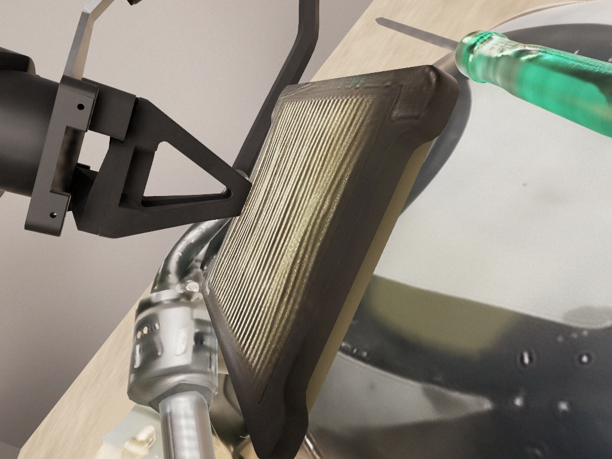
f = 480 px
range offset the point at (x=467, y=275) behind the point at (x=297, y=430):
62mm
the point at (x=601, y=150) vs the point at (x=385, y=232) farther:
The point at (x=601, y=150)
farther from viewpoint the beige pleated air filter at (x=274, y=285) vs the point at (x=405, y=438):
The point at (x=405, y=438)
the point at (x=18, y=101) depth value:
204mm
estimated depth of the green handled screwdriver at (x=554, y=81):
197mm
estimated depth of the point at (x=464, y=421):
202mm
